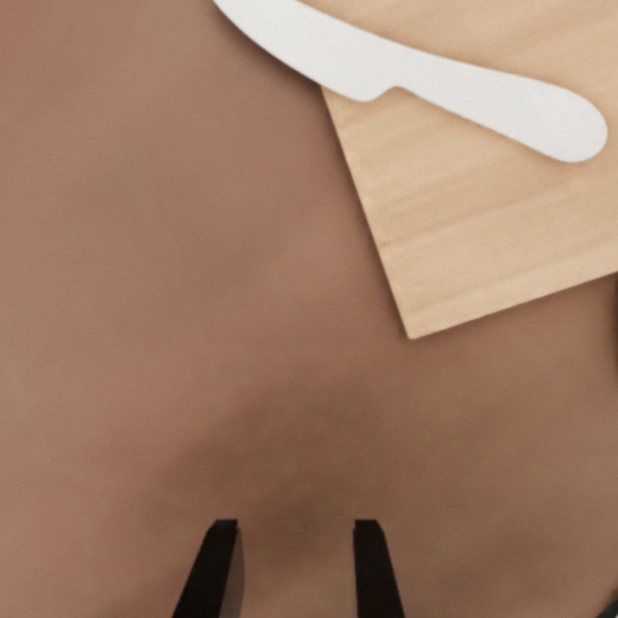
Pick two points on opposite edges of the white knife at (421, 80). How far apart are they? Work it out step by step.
True size ≈ 17.1 cm
Edges: (223, 11), (604, 144)
Apparent size = sqrt((604 - 223)^2 + (144 - 11)^2) = 404 px
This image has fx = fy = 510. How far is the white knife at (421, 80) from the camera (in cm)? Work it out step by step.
Distance from the camera = focal length * true size / apparent size = 510 * 17.1 / 404 = 21.6 cm
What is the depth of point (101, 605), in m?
0.390
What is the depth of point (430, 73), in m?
0.215
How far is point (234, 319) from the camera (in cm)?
28.6
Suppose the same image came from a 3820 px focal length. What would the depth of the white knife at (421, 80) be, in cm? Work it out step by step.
Distance from the camera = focal length * true size / apparent size = 3820 * 17.1 / 404 = 161.7 cm
